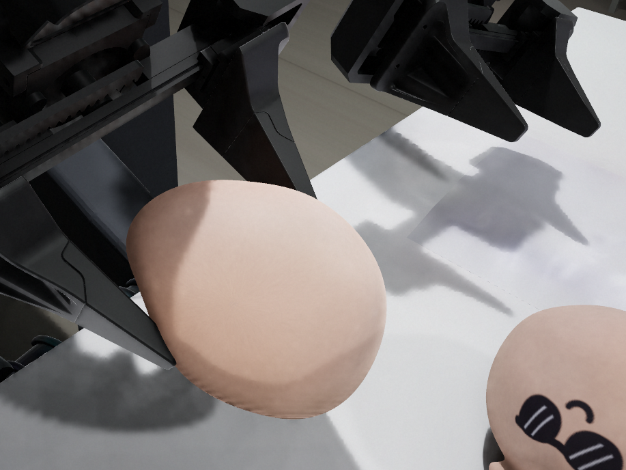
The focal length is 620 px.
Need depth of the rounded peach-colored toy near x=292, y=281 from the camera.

Measured from the camera, the rounded peach-colored toy near x=292, y=281 is 18.8 centimeters away.

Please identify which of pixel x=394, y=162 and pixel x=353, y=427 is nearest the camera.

Out of pixel x=394, y=162 and pixel x=353, y=427, closest to the camera is pixel x=353, y=427.

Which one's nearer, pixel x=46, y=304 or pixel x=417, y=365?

Between pixel x=46, y=304 and pixel x=417, y=365, the one that comes first in depth is pixel x=46, y=304.

